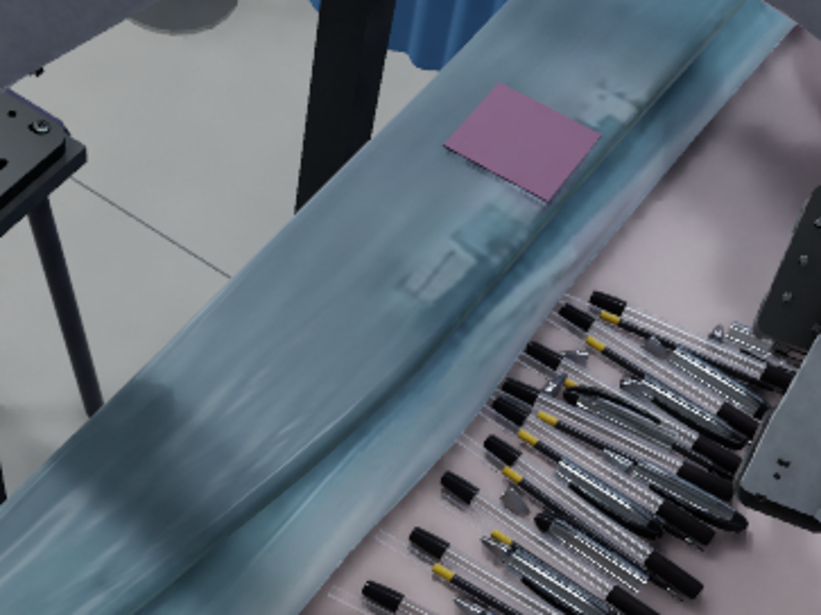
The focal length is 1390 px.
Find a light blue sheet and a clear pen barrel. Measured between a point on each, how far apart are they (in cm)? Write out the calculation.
Light blue sheet: at (211, 543), depth ≈ 62.1 cm
Clear pen barrel: at (525, 469), depth ≈ 68.2 cm
Difference in the image plane ≈ 15.7 cm
Depth difference = 68.2 - 62.1 = 6.1 cm
Total distance = √(difference in the image plane² + depth difference²) = √(15.7² + 6.1²) = 16.8 cm
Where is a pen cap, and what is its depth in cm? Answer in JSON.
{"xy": [733, 390], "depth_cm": 70.8}
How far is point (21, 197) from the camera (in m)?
0.748
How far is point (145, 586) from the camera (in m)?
0.605
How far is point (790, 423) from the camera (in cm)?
54.4
